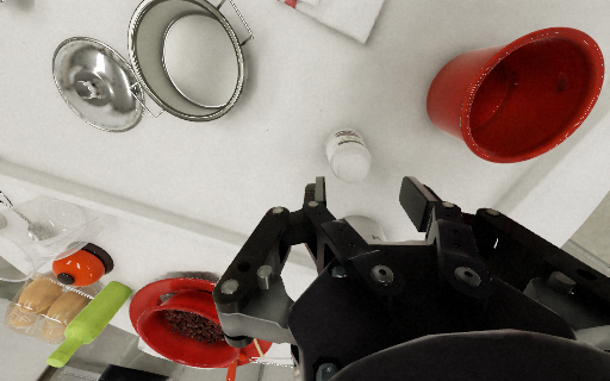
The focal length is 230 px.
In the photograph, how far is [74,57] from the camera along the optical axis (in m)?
0.225

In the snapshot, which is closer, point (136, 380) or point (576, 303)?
point (576, 303)

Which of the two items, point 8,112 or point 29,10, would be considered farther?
point 8,112

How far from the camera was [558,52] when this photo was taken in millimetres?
167

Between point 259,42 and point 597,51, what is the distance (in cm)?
25.1

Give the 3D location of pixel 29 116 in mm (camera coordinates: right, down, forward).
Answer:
(-317, -86, 264)

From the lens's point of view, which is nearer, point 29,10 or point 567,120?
point 567,120

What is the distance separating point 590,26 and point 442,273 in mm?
307

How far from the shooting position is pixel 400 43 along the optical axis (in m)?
0.218

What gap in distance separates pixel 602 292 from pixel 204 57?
11.72 inches

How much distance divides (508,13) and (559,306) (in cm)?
25.6

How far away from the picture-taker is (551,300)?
0.254ft

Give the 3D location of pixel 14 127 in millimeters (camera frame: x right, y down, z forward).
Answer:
(-343, -74, 272)

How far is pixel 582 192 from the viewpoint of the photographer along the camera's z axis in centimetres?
28.8

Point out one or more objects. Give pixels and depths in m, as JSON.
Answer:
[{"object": "small silver lid", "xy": [99, 87], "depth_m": 0.235}, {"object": "white small bottle", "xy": [350, 147], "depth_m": 0.212}, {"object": "green bottle", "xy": [91, 319], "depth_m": 0.339}, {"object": "red bowl", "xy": [193, 350], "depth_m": 0.409}, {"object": "silver pot", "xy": [169, 33], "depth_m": 0.220}, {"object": "red mug", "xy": [549, 67], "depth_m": 0.182}]

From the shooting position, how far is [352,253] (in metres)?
0.084

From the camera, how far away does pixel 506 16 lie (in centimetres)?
20.7

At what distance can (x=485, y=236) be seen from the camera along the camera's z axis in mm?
113
